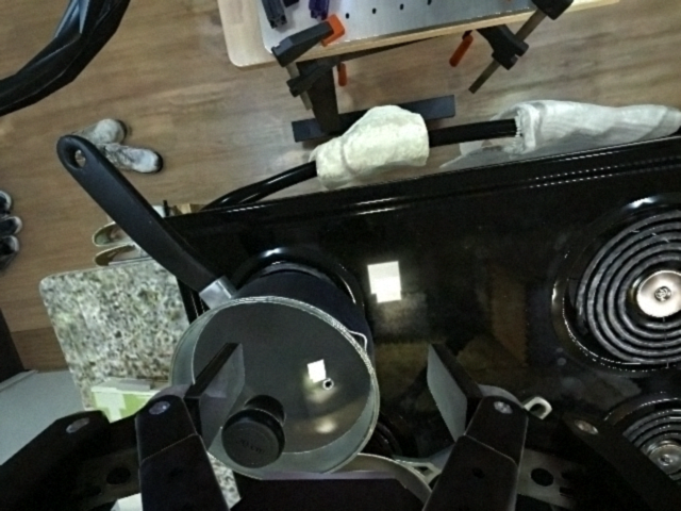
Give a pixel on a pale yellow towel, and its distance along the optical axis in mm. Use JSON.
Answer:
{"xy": [407, 142], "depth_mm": 355}

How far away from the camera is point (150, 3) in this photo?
1.09 m

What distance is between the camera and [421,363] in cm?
35.4

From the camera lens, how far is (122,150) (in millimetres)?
1142

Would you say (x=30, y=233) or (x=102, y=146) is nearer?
(x=102, y=146)

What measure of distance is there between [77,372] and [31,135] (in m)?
1.48

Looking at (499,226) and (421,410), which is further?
(421,410)

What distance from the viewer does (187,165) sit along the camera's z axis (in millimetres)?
1214

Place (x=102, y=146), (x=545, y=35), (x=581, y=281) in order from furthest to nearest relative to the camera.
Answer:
(x=102, y=146) > (x=545, y=35) > (x=581, y=281)

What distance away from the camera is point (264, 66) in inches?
16.85

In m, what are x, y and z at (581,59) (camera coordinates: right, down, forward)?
(0.969, -0.790, 1.044)

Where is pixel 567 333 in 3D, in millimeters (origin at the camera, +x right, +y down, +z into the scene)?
(288, 99, 329)

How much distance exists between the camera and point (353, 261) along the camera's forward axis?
331mm

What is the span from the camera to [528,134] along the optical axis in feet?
1.09

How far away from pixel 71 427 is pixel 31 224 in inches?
77.06

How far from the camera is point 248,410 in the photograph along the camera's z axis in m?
0.20

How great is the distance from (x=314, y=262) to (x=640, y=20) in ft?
5.42

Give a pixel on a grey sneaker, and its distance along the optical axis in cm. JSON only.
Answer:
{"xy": [144, 162], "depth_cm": 116.2}

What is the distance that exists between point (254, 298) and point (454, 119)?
1.22m

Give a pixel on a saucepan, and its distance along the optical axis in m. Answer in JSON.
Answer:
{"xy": [168, 248], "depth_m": 0.239}
